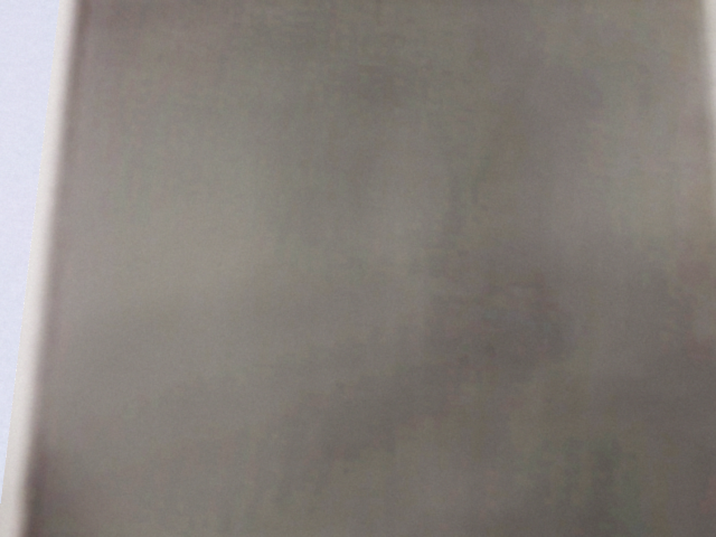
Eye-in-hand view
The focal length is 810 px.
Q1. Let me know the depth of the spot at (143, 443).
A1. 8.4 cm

Q2. The spot at (452, 255) closer than 20 cm to the lens?
A2. Yes

Q3. Looking at this photo, what's the depth of the spot at (578, 44)?
A3. 9.4 cm

Q4. camera to the spot at (445, 138) distance pls
A4. 9.1 cm

Q5. Please tell me the depth of the spot at (255, 410) as seen from the camera.
A5. 8.5 cm

Q6. Tell me the distance from the viewpoint to the spot at (85, 35).
A6. 9.5 cm

Q7. What is the depth value of the spot at (245, 449)?
A7. 8.4 cm

